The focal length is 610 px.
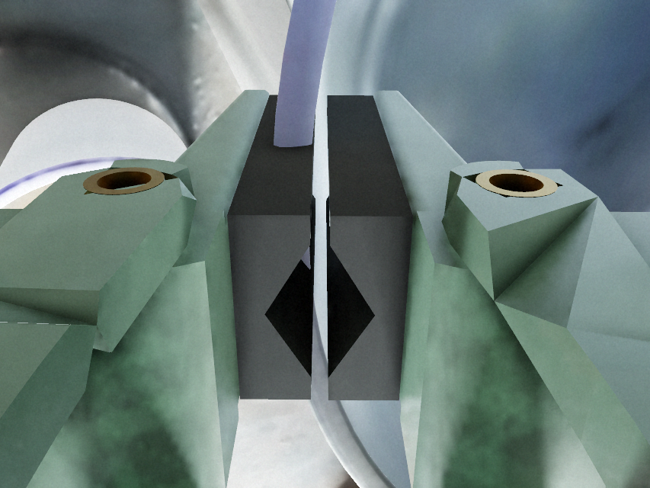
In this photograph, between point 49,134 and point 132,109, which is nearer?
point 49,134

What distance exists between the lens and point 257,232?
56 mm

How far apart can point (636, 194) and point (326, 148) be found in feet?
0.379

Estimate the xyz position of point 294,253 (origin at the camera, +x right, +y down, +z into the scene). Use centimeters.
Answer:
(-0.3, 0.1, 5.7)

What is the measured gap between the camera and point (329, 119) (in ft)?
0.281

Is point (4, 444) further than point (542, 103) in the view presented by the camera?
No

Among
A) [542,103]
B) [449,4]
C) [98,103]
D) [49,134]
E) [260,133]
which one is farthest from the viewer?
[98,103]

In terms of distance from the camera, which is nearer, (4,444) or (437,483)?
(4,444)

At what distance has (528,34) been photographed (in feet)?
0.505

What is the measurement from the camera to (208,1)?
71.7 centimetres

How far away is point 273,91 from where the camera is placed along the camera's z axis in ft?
1.944

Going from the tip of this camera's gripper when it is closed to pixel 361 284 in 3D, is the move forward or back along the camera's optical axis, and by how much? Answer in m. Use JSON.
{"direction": "back", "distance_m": 0.044}

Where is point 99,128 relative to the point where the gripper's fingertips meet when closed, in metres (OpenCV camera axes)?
(-0.254, -0.117, 0.585)

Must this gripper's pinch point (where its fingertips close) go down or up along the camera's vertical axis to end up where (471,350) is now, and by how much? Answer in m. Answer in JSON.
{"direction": "down", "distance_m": 0.022}

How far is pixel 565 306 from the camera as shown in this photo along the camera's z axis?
31mm

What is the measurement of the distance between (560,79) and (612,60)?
0.017 metres

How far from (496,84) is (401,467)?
3.82 inches

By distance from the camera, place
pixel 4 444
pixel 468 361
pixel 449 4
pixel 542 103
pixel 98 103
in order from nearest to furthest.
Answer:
pixel 4 444
pixel 468 361
pixel 449 4
pixel 542 103
pixel 98 103

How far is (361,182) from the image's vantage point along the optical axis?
6.3 cm

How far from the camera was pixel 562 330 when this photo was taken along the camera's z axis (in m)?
0.029

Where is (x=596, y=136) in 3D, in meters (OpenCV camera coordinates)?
(0.078, -0.031, 0.176)

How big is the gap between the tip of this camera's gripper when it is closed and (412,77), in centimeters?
5.7

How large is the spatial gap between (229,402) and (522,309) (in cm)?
3.2

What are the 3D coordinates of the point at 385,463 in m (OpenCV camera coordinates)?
(0.011, 0.040, 0.112)

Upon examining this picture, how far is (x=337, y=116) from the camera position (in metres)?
0.087

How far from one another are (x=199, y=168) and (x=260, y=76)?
594 millimetres
